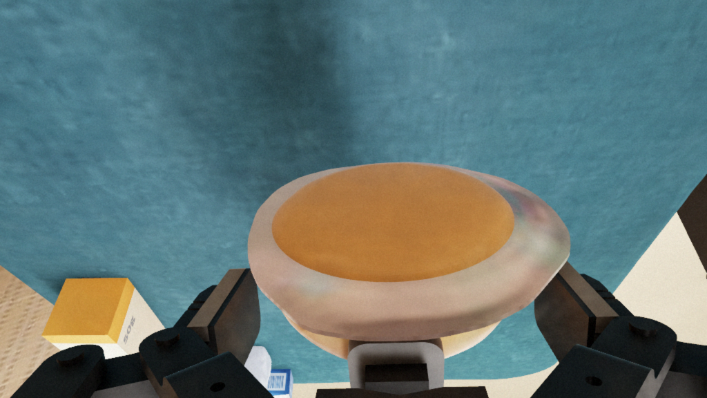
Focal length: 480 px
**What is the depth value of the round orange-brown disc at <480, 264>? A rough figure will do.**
Close to 4 in.

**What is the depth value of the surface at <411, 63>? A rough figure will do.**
Close to 12 in.

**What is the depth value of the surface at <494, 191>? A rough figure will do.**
Close to 6 in.

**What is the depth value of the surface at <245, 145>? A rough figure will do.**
Close to 15 in.

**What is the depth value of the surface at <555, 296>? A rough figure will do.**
Close to 5 in.

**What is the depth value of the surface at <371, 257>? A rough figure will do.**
Close to 4 in.

